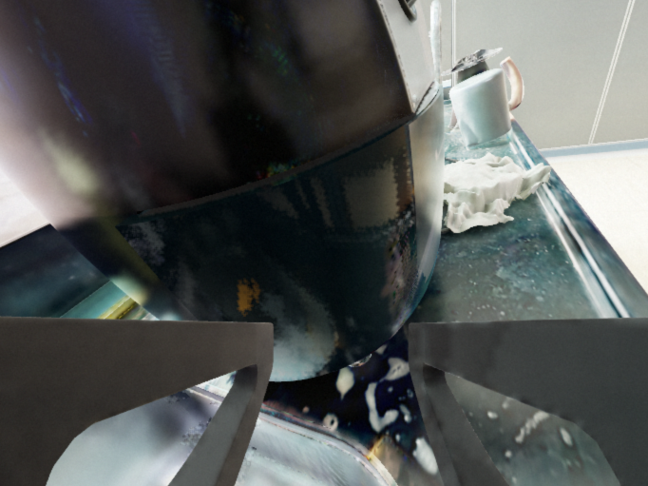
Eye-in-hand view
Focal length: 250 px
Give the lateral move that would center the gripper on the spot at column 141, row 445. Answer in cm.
21.6 centimetres to the left
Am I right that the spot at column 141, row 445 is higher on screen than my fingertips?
No
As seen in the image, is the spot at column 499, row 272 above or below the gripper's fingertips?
Above
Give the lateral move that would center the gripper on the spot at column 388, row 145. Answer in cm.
1.9 centimetres to the right
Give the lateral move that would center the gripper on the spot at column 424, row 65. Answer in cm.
5.0 centimetres to the right
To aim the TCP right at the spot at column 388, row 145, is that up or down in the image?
Up
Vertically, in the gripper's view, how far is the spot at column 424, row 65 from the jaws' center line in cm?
13.6 centimetres up
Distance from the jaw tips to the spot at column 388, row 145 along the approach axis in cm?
1.8 centimetres
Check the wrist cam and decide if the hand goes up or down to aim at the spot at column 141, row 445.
Down
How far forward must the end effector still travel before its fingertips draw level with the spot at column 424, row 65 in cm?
6.8 centimetres
